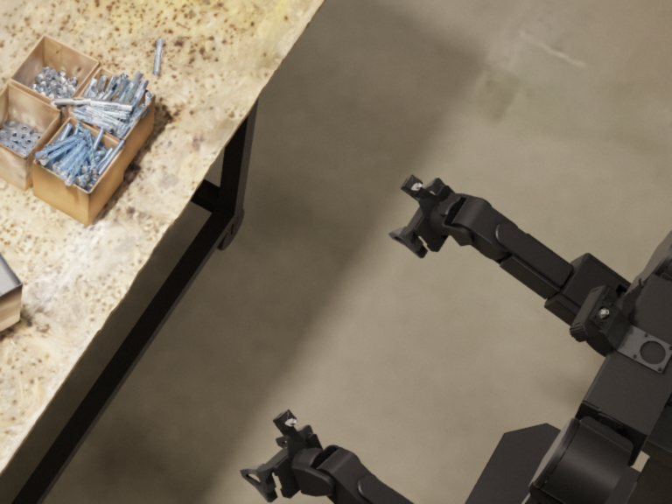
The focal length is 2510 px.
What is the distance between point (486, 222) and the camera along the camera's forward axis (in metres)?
4.26

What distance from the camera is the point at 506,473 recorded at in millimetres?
4766

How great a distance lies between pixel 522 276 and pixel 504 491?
2.006ft

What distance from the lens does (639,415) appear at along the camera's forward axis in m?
3.78

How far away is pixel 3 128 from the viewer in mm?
4307

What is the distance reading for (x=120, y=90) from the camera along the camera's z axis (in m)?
4.25

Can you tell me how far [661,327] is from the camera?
3859 mm

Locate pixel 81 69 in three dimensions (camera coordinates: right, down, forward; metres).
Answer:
(-0.437, -0.314, 4.319)

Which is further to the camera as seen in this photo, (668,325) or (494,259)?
(494,259)

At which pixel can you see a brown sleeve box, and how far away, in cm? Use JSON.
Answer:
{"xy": [137, 128], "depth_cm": 424.5}

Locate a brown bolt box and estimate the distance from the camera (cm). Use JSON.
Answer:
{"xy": [58, 194], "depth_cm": 420.7}

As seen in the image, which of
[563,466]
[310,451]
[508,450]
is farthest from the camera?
[508,450]

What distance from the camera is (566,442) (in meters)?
3.74

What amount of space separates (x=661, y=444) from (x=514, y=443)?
92.5cm

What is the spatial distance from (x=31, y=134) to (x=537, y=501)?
1.12 meters

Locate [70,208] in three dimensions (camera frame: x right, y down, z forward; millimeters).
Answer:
(-447, -73, 4223)

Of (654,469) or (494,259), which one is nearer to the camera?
(654,469)

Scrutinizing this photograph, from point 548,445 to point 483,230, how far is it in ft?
2.29

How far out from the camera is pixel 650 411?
3.79 metres
